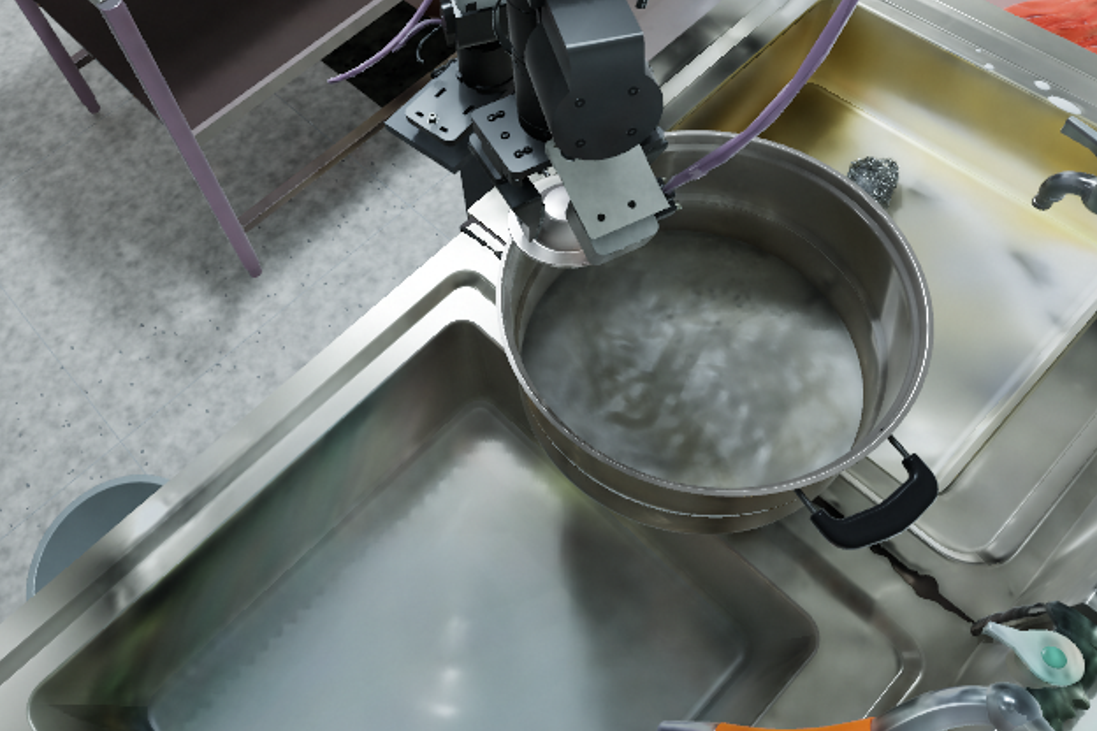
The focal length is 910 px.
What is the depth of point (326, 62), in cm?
235.6
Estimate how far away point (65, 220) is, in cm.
219.0
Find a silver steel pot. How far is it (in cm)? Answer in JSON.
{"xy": [774, 373], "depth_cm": 79.1}
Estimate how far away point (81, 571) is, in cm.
79.6
